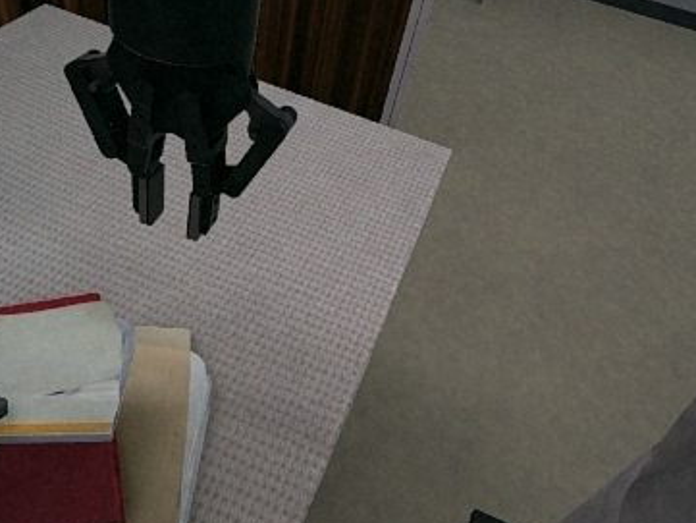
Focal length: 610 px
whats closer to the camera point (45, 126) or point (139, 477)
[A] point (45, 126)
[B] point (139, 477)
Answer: B
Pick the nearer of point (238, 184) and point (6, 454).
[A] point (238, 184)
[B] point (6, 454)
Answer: A
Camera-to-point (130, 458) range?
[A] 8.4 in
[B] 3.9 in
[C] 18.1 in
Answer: C
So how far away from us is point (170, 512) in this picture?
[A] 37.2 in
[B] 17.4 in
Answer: B
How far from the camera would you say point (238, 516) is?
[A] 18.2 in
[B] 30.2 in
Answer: A
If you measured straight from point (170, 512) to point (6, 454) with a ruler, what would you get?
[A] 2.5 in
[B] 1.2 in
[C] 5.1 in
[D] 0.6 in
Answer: C
